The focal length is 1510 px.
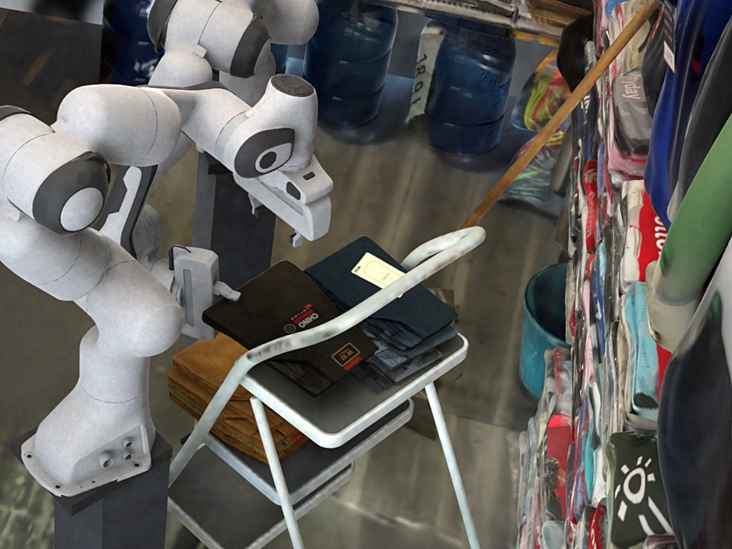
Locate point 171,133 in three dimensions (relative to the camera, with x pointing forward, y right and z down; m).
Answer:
(2.105, -0.272, -0.197)

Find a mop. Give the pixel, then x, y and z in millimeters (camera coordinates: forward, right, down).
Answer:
(603, 66), at (3008, 474, -416)

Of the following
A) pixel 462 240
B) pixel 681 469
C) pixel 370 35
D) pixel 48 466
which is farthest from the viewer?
pixel 370 35

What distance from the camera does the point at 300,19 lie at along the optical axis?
9.428 ft

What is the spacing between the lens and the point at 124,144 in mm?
2046

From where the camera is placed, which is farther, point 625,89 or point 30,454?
point 625,89

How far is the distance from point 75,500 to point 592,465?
35.53 inches

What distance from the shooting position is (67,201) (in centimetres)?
195.4

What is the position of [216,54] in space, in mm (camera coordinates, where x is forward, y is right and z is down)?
(2578, -255, -376)

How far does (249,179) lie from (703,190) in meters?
0.837

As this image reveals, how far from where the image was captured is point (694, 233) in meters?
1.950

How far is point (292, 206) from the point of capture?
243.1 centimetres

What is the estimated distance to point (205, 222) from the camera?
3.242 m

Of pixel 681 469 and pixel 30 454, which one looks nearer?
pixel 681 469

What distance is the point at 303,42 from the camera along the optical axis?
114.82 inches

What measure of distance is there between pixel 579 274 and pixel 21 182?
1.502m

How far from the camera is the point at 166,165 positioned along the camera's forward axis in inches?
102.22

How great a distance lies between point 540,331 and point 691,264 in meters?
1.631
